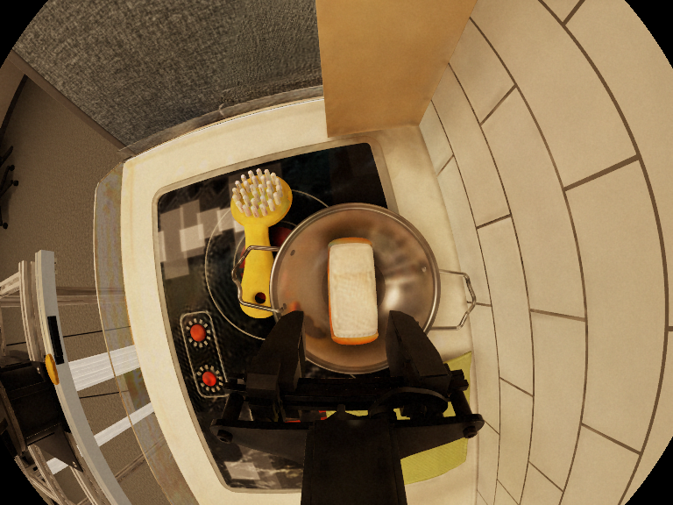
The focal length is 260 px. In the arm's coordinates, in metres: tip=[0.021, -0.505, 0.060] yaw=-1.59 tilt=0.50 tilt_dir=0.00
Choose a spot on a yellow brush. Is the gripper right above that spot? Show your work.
Yellow brush: at (268, 208)
Going straight down, the gripper lands at: (345, 325)
Offset right in the image ≈ -0.048 m
Offset up in the image ≈ 0.070 m
Image right, in the arm's axes = (cos(yaw), sin(yaw)) = (cos(-1.59), sin(-1.59)) = (-0.019, -1.000)
Image up, in the arm's axes = (-sin(yaw), cos(yaw)) = (1.000, -0.019)
Move = offset right · image right + offset up · image up = -0.048 · (-0.019, -1.000) + 0.070 · (1.000, -0.019) = (0.071, 0.047) m
Target = tip + move = (0.021, -0.505) + (0.071, 0.047) = (0.092, -0.458) m
Length of the move = √(0.071² + 0.047²) = 0.085 m
Lined up (within 0.02 m)? 0.085 ≥ 0.02, so no
